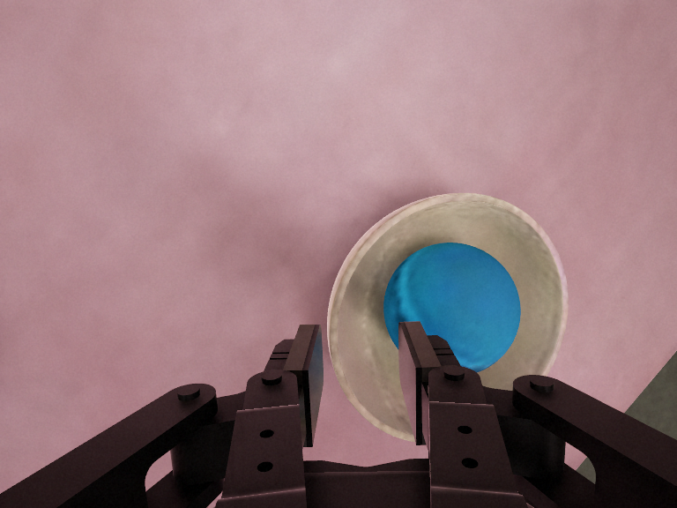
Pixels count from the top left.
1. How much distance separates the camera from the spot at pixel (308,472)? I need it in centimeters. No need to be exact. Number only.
8
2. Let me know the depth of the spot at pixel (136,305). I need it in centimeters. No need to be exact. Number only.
23
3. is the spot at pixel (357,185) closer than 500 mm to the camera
Yes.
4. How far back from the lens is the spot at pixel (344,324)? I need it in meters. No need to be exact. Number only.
0.23
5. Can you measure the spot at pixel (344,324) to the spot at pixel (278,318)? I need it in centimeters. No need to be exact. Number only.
4
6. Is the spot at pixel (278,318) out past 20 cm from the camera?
Yes.
